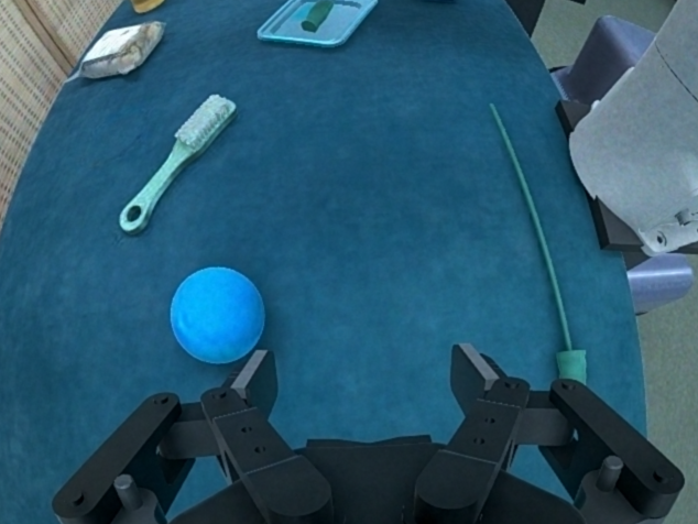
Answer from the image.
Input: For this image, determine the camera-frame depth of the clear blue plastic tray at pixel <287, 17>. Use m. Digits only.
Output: 0.387
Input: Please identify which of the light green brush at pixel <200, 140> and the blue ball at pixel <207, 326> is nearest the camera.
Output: blue ball
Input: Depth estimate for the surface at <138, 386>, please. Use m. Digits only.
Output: 0.236
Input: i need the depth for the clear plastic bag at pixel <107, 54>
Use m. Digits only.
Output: 0.346
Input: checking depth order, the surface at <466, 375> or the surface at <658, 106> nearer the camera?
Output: surface at <466, 375>
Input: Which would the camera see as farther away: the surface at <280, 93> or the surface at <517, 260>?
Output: surface at <280, 93>
